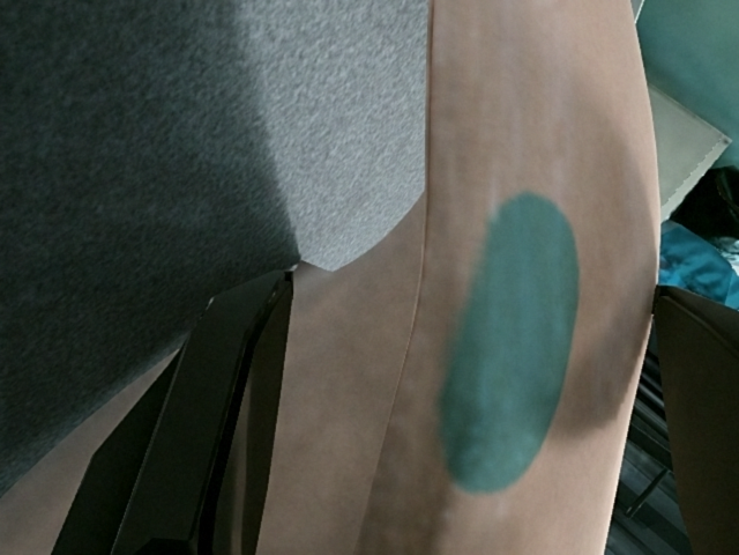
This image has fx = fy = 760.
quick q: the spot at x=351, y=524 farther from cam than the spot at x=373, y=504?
Yes
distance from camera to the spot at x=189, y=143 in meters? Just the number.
0.319
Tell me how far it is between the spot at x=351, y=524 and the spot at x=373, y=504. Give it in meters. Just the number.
0.066
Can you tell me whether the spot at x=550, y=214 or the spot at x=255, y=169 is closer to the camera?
spot at x=550, y=214
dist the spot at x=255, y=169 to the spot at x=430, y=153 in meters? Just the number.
0.305
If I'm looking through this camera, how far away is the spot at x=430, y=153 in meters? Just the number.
0.084
